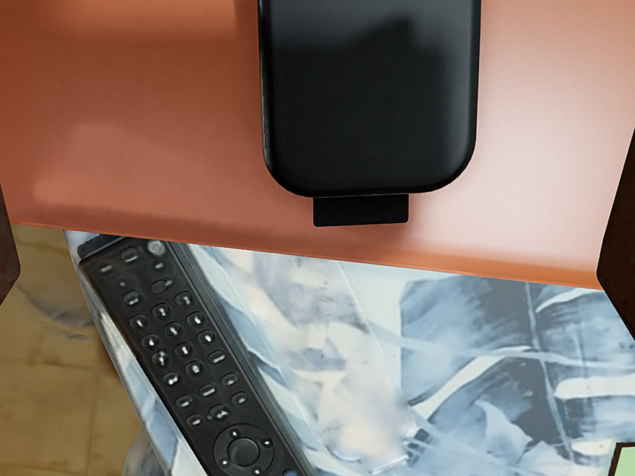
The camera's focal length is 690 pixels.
left or right from the fingertips to the large black remote control at x=165, y=295 = left
the point at x=116, y=325 L-R distance from jaws (cm; use signs: + is left) = 8.5
claw tip to the point at x=621, y=354 distance (cm) = 29.6
sideways offset of the point at x=111, y=346 from fingertips (cm; use signs: + is left) = 9.4
the large black remote control at x=165, y=295 ahead of fingertips along the gripper's pointing direction (cm) = 17.2
